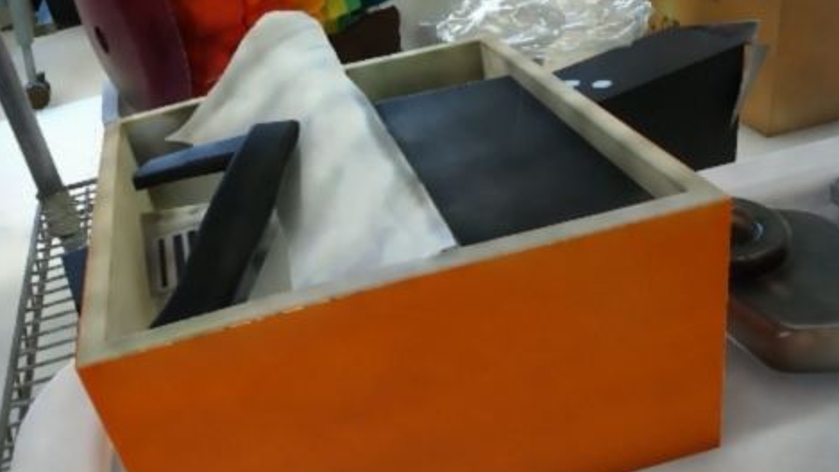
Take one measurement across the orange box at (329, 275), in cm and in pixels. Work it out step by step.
True size ≈ 13.2 cm
Edge pixels: (77, 344), (701, 175)
Size in pixels = √((701 − 77)² + (344 − 175)²) = 646 px
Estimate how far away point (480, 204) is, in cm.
18.8
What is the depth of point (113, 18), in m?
0.542
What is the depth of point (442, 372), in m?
0.163
